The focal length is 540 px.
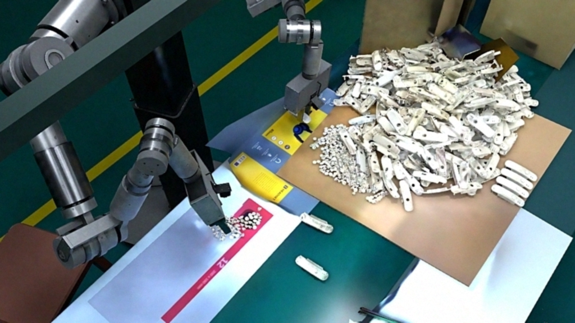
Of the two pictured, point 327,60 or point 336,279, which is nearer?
point 336,279

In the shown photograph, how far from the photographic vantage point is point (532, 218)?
142.2 cm

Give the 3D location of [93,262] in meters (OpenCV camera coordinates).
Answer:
(-0.627, 0.327, 1.740)

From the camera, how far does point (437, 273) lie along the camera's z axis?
1.334 m

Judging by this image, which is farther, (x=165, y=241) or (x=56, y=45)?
(x=165, y=241)

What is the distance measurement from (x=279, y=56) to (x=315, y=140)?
4.484ft

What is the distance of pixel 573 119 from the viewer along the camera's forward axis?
161.5cm

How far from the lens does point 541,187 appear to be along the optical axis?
1.478 meters

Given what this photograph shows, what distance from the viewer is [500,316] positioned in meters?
1.273

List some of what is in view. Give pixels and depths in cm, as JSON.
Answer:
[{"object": "dark card", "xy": [463, 46], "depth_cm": 163.7}, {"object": "white sheet", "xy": [499, 286], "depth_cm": 131.5}, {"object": "white elongated plastic casing", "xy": [350, 147], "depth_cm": 151.4}]

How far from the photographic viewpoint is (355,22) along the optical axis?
2.986m

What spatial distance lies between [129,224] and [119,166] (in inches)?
13.12

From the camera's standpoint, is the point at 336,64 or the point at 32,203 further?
the point at 32,203

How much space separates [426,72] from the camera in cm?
159.2

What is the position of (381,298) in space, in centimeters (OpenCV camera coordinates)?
(22.7, 33.2, 130.2)

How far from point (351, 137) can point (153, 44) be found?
98.3 cm

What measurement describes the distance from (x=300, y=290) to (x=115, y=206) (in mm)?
486

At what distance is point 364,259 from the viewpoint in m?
1.361
